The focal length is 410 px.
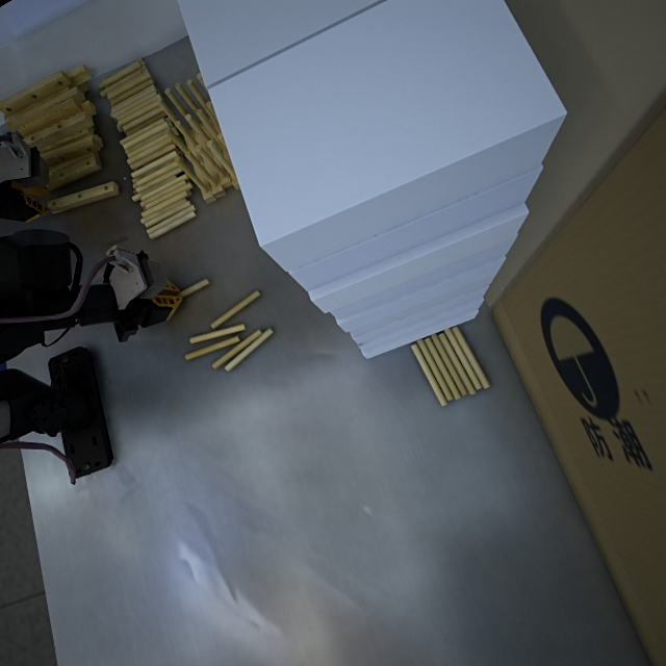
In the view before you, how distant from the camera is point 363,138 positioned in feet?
0.640

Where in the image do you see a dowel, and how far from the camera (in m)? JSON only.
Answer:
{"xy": [469, 383], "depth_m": 0.550}

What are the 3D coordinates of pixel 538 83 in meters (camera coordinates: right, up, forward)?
(0.091, 0.110, 0.182)

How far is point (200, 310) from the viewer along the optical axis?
0.656m

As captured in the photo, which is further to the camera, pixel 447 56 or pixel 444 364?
pixel 444 364

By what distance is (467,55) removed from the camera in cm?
19.1

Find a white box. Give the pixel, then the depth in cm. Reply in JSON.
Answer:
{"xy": [493, 227], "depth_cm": 25.9}

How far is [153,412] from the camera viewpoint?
644mm

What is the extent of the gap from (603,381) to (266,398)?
16.99 inches

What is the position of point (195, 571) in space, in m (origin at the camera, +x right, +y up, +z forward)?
(-0.198, -0.342, 0.592)

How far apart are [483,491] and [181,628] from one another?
462 millimetres

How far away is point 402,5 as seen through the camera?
0.202 m

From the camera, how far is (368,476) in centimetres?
56.5

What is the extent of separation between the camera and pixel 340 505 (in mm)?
567

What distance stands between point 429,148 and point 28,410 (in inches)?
22.83

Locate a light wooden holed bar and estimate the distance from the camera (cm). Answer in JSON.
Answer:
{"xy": [96, 190], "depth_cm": 71.5}

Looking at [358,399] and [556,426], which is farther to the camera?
[358,399]

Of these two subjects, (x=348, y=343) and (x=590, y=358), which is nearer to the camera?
(x=590, y=358)

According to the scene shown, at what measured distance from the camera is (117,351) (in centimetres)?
67.4

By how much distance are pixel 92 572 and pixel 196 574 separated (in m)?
0.171
